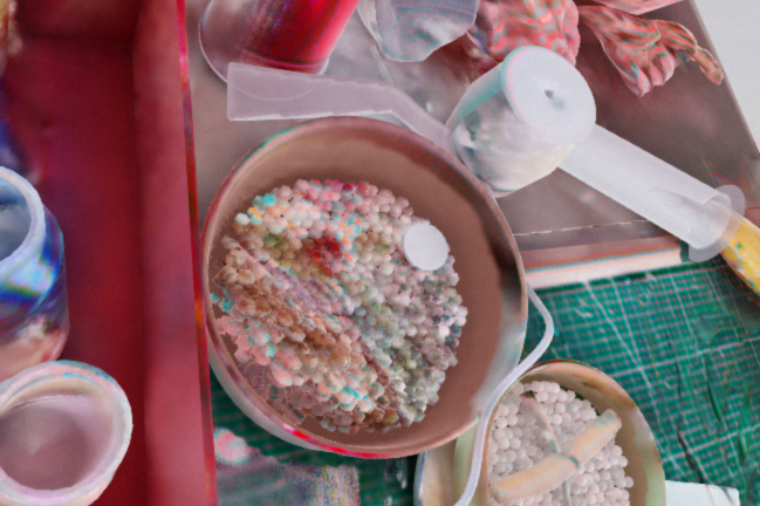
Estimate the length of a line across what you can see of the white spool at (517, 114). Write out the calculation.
Physical span ≈ 6.2 cm
Edge pixels: (480, 76), (562, 160)
Apparent span = √((562 - 480)² + (160 - 76)²) = 117 px
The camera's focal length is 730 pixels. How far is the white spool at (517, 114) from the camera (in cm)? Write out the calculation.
Distance = focal length × physical span / apparent span = 730 × 6.2 / 117 = 38.7 cm
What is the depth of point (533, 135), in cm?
36.5
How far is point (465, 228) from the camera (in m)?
0.37
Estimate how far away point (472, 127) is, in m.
0.38
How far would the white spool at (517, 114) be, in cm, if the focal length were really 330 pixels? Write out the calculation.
Distance = focal length × physical span / apparent span = 330 × 6.2 / 117 = 17.5 cm
